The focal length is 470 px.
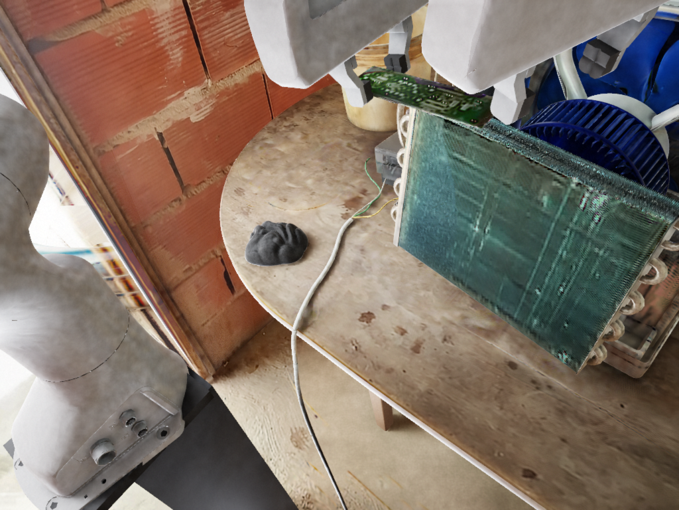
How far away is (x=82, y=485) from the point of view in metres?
0.534

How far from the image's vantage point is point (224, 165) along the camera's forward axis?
1209mm

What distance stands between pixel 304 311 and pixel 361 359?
0.376 ft

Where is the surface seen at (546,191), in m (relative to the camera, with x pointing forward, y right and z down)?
(0.445, 0.196, -0.060)

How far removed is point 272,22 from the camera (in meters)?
0.316

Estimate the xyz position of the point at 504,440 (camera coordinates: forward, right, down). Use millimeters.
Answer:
(525, 185, 208)

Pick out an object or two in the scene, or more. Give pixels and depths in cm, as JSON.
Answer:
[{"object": "white power cord", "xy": [334, 252], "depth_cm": 74.9}, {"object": "green circuit board", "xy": [479, 112], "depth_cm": 36.4}, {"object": "black rag", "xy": [285, 243], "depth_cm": 75.3}]

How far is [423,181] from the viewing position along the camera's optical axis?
0.565 metres

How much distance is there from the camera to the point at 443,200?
0.552 metres

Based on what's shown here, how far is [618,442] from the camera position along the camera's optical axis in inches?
20.00

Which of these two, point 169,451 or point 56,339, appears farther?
point 169,451

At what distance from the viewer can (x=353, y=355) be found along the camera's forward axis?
0.625 m

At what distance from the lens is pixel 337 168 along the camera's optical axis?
2.989ft

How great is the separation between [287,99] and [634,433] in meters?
1.088

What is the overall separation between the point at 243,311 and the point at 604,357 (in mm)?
1190

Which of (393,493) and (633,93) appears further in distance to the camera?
(393,493)

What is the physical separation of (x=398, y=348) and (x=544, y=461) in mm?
209

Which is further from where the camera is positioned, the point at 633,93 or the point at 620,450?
the point at 633,93
